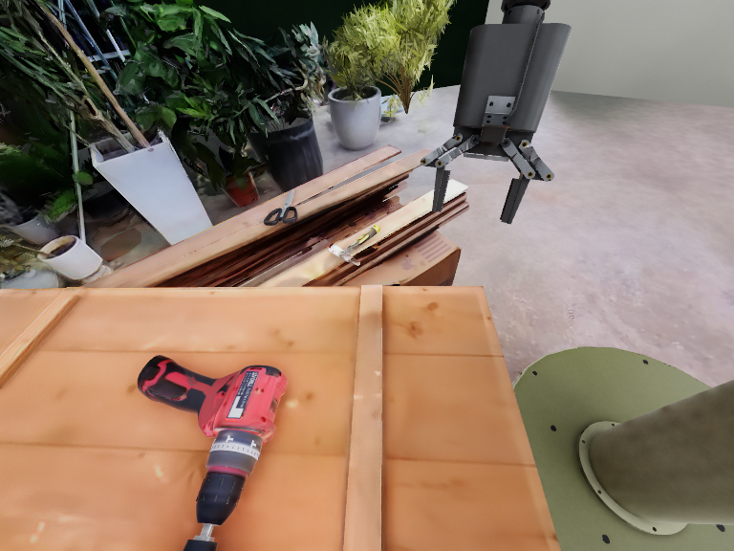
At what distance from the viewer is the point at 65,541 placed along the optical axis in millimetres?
280

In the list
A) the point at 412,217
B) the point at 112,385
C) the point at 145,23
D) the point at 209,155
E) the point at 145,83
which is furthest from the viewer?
the point at 209,155

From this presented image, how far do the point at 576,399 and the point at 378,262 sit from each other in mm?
605

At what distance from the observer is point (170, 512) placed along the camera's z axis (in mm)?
290

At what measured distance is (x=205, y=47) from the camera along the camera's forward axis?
3.625 ft

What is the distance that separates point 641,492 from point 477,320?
0.44m

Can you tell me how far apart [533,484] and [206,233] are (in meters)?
0.78

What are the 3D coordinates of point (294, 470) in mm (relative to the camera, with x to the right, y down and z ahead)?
(-81, 220, 308)

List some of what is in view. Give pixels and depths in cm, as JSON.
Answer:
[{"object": "potted plant", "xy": [157, 181], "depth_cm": 138.3}, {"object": "lumber board", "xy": [232, 242], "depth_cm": 64.3}, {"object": "red cordless drill", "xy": [220, 409], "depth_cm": 30.5}, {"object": "white pot", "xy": [89, 269], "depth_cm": 146.7}, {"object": "dark board", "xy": [306, 230], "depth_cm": 76.9}]

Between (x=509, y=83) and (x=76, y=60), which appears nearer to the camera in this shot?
(x=509, y=83)

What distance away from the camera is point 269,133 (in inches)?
63.25

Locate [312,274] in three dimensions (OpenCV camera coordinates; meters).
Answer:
(-0.144, -0.004, 0.713)

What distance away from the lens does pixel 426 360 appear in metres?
0.38

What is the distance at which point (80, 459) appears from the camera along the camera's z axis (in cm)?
32.8

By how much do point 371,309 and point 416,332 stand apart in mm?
77

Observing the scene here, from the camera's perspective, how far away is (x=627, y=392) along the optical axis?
679 mm

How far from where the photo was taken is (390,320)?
1.402 feet

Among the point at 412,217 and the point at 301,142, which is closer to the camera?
the point at 412,217
